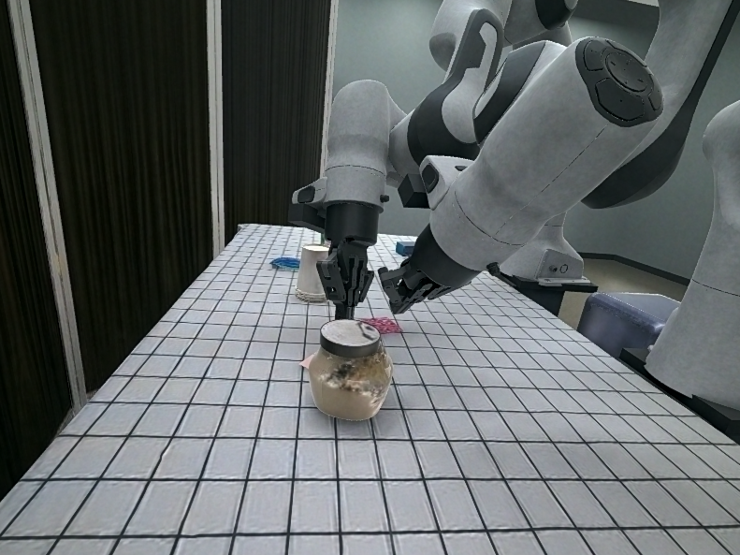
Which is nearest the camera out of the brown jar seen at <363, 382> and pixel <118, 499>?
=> Pixel <118, 499>
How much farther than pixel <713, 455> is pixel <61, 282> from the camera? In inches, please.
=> 24.0 inches
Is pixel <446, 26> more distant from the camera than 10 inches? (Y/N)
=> Y
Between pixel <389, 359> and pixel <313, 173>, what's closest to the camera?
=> Pixel <389, 359>
